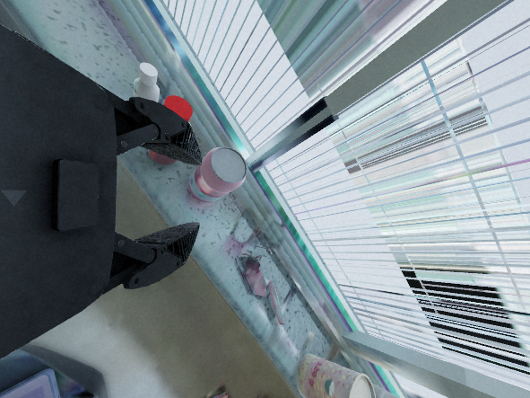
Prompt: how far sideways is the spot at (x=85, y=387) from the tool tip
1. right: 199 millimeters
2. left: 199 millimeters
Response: 2

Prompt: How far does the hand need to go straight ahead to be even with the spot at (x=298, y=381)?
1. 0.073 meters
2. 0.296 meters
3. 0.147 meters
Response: 3

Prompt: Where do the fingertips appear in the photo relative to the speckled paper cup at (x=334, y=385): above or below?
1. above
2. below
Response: 1

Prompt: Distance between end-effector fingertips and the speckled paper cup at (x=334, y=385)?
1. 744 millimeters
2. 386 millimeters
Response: 2

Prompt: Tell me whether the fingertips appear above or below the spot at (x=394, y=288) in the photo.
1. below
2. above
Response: 2

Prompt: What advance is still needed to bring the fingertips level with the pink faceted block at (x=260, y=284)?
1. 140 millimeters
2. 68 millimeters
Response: 1

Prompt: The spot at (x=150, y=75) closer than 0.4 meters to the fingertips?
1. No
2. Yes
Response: 2

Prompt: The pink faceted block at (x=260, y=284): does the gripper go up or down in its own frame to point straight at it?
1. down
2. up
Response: 1

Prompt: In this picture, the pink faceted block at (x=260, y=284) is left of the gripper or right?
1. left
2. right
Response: 2

